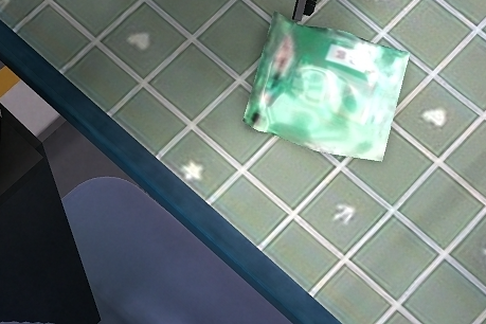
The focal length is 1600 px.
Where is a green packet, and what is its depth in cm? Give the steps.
Position in the image: (327, 85)
Edges: (257, 70), (395, 109)
Apparent span = sqrt((395 - 257)^2 + (109 - 70)^2) = 143 px
Physical span ≈ 10.4 cm
Distance from the camera = focal length * physical span / apparent span = 1600 * 10.4 / 143 = 116.4 cm
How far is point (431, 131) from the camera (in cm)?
114.4
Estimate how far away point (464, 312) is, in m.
1.091
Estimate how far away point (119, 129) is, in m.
1.141
